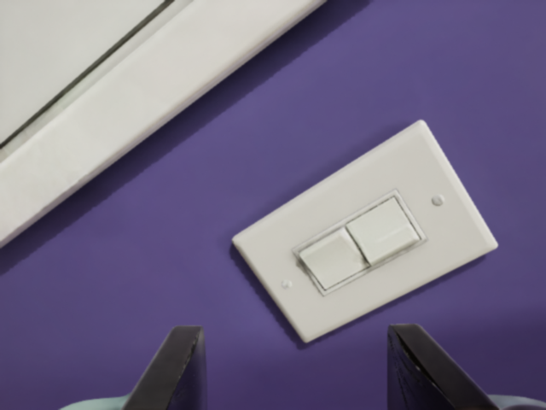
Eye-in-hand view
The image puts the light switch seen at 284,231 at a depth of 25.2 centimetres.
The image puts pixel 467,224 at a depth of 23.3 centimetres.
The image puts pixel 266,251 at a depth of 25.8 centimetres.
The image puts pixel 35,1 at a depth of 24.8 centimetres.
